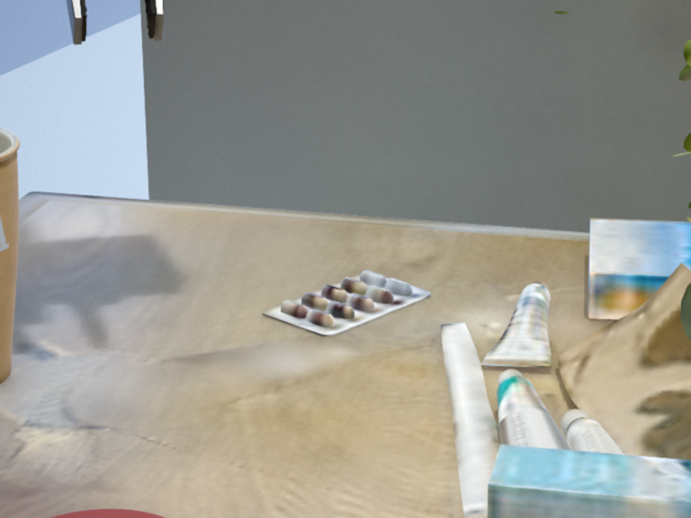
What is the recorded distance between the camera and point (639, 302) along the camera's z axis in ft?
3.534

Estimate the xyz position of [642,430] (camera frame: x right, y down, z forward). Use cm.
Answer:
(14.4, 8.3, 92.0)

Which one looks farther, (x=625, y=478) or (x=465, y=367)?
(x=465, y=367)

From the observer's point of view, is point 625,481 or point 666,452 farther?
point 666,452

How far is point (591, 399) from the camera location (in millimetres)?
957

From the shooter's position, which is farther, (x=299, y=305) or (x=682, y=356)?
(x=299, y=305)

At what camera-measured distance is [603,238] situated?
1135 millimetres

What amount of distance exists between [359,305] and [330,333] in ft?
0.130

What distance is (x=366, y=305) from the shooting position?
1.093 m

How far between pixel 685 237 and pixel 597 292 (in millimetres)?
90

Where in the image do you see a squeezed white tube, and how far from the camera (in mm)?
(523, 338), 1043 mm

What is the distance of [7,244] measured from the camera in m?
0.975

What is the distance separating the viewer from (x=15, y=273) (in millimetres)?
995

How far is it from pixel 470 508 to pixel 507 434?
0.225 feet

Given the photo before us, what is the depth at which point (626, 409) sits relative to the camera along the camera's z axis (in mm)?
941

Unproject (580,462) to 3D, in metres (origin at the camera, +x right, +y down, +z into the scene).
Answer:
(0.101, 0.088, 0.816)

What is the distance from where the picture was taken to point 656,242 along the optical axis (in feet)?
3.708
